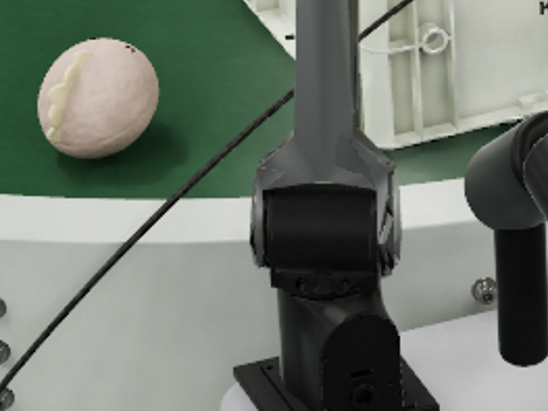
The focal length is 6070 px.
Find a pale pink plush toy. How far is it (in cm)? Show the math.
Position in the image: (90, 97)
Endpoints: (52, 144), (142, 54)
Apparent span = √((142 - 52)² + (144 - 54)²) = 127 px
Real span ≈ 9.4 cm
Depth = focal length · real span / apparent span = 6070 · 9.4 / 127 = 449.3 cm
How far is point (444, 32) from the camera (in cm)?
434.7
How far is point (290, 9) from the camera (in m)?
4.550
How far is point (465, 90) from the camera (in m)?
4.392
